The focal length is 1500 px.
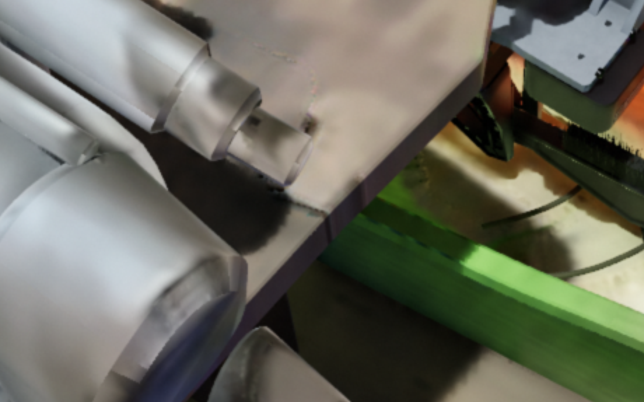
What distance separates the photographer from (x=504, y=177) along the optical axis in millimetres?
737

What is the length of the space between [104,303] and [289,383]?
46 millimetres

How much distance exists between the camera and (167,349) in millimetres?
313

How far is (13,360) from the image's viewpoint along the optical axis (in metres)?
0.312

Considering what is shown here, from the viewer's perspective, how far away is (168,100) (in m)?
0.346

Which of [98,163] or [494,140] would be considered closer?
[98,163]

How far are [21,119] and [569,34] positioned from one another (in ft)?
1.059

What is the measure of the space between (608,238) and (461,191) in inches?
2.99

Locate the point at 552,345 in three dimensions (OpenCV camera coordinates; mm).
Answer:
(99, 62, 641)

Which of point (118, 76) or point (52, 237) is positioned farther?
point (118, 76)

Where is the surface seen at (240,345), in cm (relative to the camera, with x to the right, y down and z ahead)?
(-1.8, 3.1, 32.8)

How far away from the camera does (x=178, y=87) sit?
34.6cm

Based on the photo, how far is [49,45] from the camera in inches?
13.68

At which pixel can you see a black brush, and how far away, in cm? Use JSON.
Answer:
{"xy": [599, 171], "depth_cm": 68.1}

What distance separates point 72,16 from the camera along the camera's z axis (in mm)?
345

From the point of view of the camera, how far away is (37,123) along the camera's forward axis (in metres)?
0.323

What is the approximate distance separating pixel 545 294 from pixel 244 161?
0.242 metres

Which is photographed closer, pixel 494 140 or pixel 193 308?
pixel 193 308
